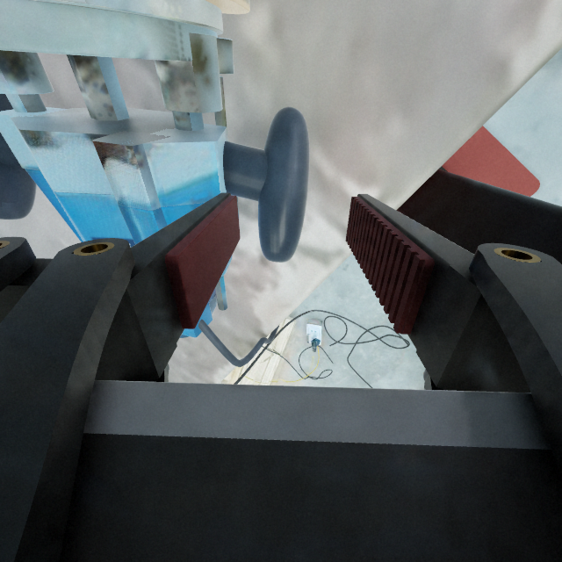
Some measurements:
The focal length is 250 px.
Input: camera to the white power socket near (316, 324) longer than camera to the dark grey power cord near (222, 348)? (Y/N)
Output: Y
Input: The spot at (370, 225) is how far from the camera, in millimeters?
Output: 87 millimeters
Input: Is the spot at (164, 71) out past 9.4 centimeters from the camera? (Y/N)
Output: Y
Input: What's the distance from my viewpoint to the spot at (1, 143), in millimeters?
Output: 186 millimeters
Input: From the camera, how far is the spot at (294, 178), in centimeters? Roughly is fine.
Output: 15 centimeters
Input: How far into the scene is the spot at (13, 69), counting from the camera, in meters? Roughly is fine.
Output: 0.15 meters
